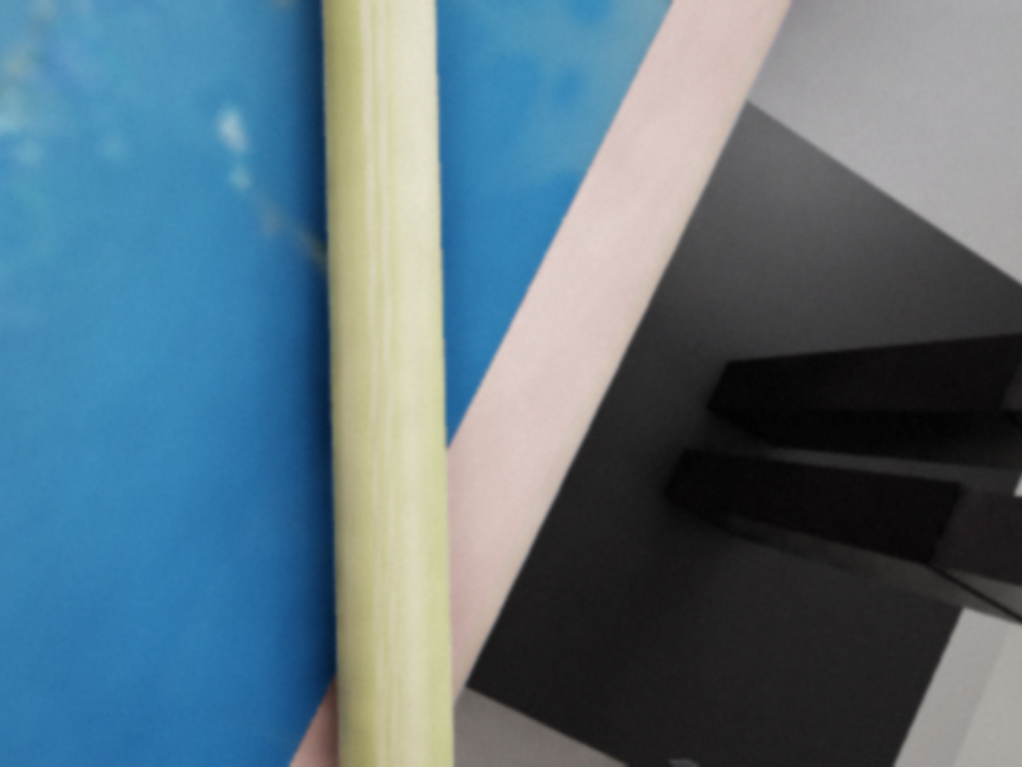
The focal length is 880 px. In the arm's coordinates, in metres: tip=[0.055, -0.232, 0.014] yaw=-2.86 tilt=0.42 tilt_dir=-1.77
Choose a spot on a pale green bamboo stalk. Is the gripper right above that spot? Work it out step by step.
Pale green bamboo stalk: pixel (407, 614)
Spot straight below the gripper: (413, 673)
Offset right in the image ≈ -0.001 m
Offset up in the image ≈ 0.011 m
Image right, in the arm's axes = (cos(yaw), sin(yaw)) = (cos(-2.86), sin(-2.86)) = (-0.961, -0.278)
Image up, in the arm's axes = (-sin(yaw), cos(yaw)) = (0.278, -0.961)
Move = offset right × image right + offset up × image up = -0.001 × (-0.961, -0.278) + 0.011 × (0.278, -0.961) = (0.004, -0.010) m
Target = tip + move = (0.055, -0.232) + (0.004, -0.010) = (0.059, -0.242) m
Distance to move = √(0.004² + (-0.010)²) = 0.011 m
Lined up (within 0.02 m)? 0.011 < 0.02, so yes
